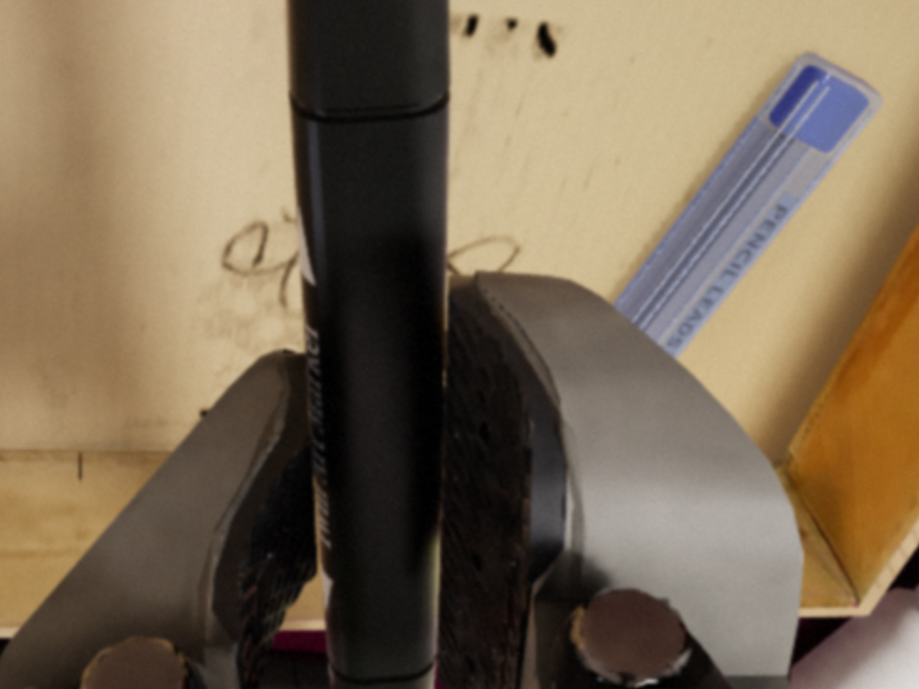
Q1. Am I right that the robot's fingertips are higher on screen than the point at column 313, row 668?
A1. yes

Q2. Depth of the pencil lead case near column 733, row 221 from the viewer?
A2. approx. 199 mm

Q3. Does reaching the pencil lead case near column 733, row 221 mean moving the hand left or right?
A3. right

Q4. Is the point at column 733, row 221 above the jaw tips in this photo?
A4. yes

